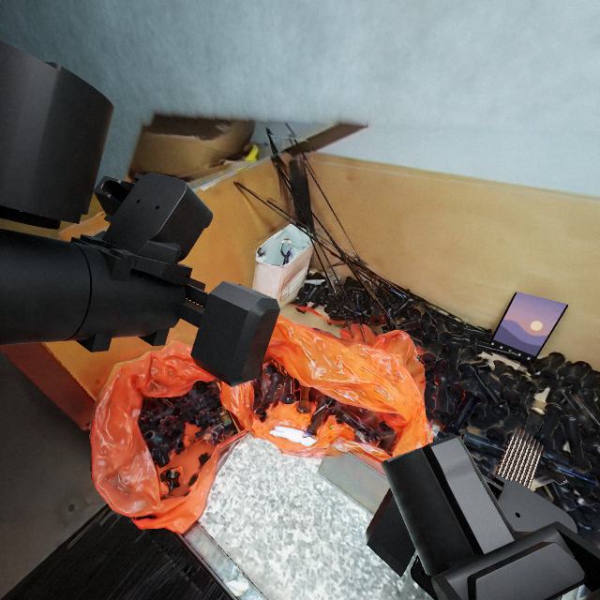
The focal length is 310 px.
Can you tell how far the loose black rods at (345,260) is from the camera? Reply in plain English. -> The loose black rods at (345,260) appear at a camera distance of 59.3 cm.
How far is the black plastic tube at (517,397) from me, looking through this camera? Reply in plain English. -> The camera is separated from the black plastic tube at (517,397) by 48.1 cm.
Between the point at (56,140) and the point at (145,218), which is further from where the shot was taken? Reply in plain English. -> In terms of distance to the camera, between the point at (145,218) and the point at (56,140) the larger belongs to the point at (145,218).
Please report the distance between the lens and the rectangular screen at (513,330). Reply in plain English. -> The z-distance from the camera to the rectangular screen at (513,330) is 57.5 cm.
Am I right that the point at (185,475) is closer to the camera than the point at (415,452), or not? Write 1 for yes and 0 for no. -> 0
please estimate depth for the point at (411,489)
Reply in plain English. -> Along the camera's viewing axis, the point at (411,489) is 18.5 cm out.
